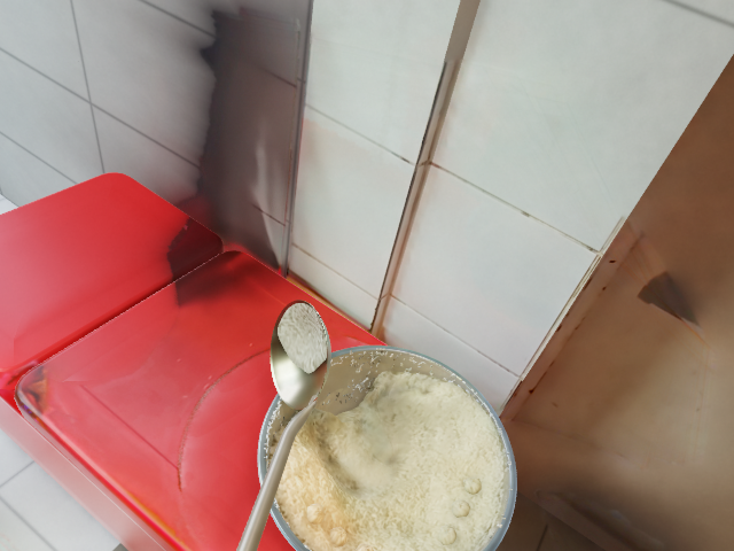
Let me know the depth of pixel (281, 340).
I'd say 0.776 m.
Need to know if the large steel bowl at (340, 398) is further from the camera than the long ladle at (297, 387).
yep
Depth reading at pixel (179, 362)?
0.914 m.
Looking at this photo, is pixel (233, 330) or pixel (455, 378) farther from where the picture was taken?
Probably pixel (233, 330).
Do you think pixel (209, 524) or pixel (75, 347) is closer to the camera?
pixel (209, 524)
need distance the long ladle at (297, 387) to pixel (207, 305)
roughly 0.345 m
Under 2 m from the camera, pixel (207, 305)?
yep
